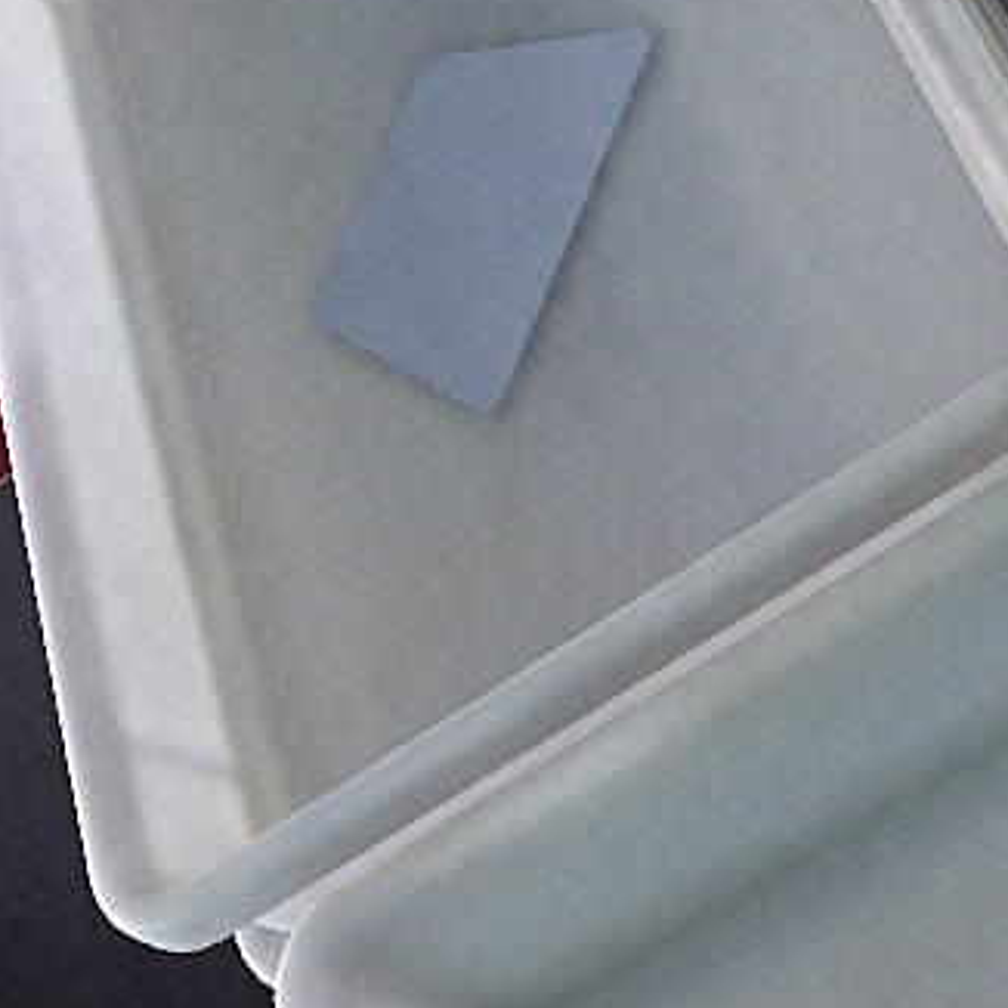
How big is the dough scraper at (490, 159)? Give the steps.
Actual size ≈ 11.5 cm
Edges: (400, 370), (540, 43)
Size in the image = sqrt((540 - 400)^2 + (370 - 43)^2) = 356 px
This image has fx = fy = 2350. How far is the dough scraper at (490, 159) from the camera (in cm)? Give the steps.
Depth = focal length * actual size / size in the image = 2350 * 11.5 / 356 = 75.9 cm
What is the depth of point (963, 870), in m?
0.560
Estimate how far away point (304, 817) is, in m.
0.566
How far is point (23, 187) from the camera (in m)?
0.746
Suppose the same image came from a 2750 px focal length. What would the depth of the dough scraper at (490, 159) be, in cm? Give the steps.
Depth = focal length * actual size / size in the image = 2750 * 11.5 / 356 = 88.8 cm
